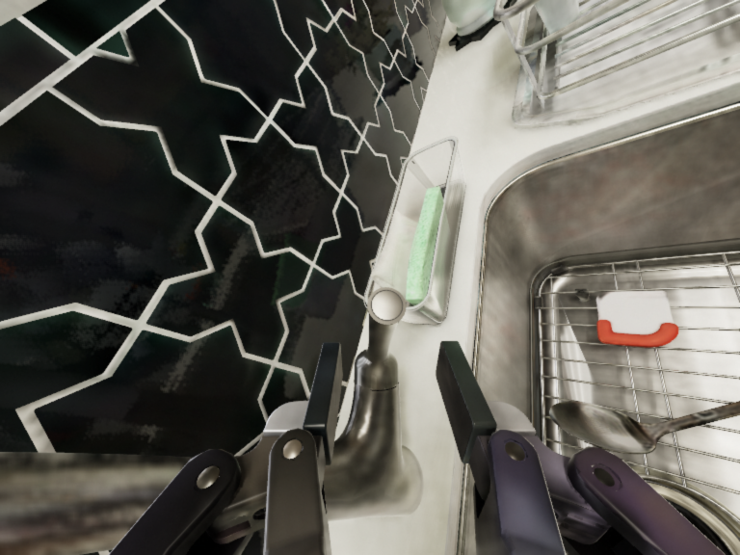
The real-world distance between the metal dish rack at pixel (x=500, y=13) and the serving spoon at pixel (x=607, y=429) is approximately 46 cm.
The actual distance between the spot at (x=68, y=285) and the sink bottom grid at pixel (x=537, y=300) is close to 53 cm.
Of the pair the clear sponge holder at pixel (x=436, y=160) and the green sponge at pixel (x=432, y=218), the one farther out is the clear sponge holder.
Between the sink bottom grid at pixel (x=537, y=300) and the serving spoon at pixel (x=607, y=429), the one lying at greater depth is the sink bottom grid.
